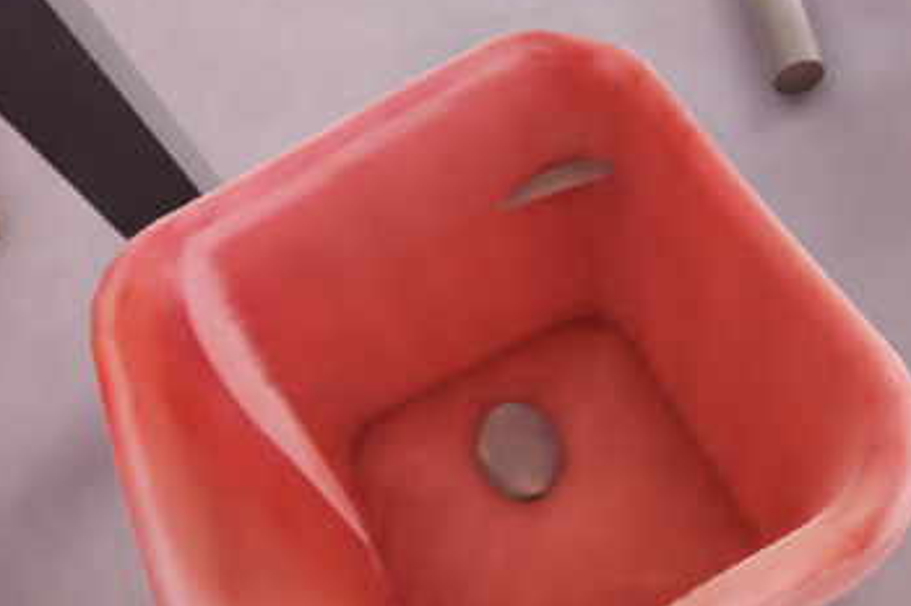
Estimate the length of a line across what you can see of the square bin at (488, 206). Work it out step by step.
Real span ~ 19.4 cm
Edges: (154, 603), (801, 245)
Span in the image = sqrt((801 - 154)**2 + (603 - 245)**2) = 739 px
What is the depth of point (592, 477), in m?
0.39
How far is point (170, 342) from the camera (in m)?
0.30
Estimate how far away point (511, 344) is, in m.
0.42
